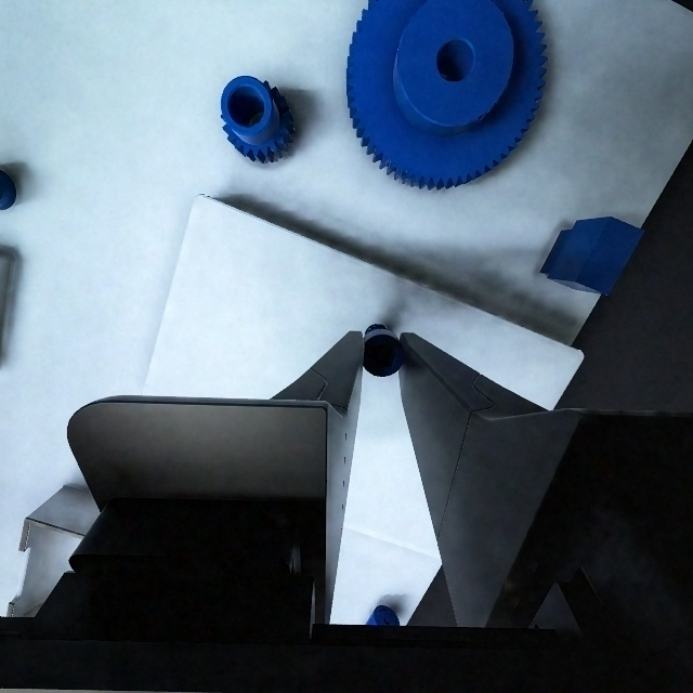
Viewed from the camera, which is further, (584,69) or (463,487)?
(584,69)

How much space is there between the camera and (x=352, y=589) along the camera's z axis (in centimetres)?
17.8

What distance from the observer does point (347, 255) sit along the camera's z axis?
0.399 ft

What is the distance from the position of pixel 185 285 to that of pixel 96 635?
10.7 centimetres

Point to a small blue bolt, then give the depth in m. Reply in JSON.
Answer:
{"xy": [386, 342], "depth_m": 0.101}

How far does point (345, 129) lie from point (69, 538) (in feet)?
0.705

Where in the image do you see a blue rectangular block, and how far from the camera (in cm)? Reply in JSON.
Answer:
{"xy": [597, 256], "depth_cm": 10.9}

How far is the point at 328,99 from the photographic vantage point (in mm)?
121

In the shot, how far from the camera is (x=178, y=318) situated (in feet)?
0.418

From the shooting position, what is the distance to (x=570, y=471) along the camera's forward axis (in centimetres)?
4.1

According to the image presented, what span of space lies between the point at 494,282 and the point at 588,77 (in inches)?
2.85

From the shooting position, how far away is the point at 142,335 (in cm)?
14.3

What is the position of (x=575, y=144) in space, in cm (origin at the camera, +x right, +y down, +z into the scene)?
(8.1, -7.1, 12.4)

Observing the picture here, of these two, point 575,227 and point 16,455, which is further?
point 16,455

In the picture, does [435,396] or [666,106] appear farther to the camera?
[666,106]

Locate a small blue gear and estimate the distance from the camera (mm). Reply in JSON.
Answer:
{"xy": [244, 103], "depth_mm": 112}

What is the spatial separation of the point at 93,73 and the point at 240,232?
7.3 cm

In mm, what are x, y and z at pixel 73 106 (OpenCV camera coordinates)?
(-94, -83, 122)

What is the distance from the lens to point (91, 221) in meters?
0.132

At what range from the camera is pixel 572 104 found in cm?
12.1
